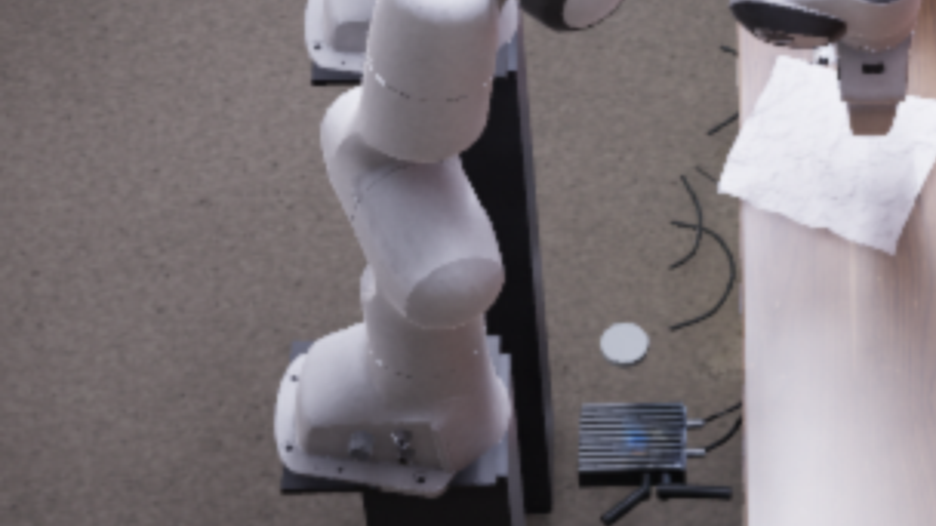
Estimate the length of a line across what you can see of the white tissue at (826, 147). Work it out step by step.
Real size ~ 19.6 cm
Edges: (747, 120), (923, 180)
Apparent size = sqrt((923 - 747)**2 + (180 - 120)**2) = 186 px
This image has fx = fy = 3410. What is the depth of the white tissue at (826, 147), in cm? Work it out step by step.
Distance from the camera = focal length * real size / apparent size = 3410 * 19.6 / 186 = 359.3 cm
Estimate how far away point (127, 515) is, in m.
4.22
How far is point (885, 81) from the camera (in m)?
3.24
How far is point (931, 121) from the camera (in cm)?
351.8
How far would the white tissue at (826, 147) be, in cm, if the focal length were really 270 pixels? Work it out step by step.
Distance from the camera = focal length * real size / apparent size = 270 * 19.6 / 186 = 28.5 cm
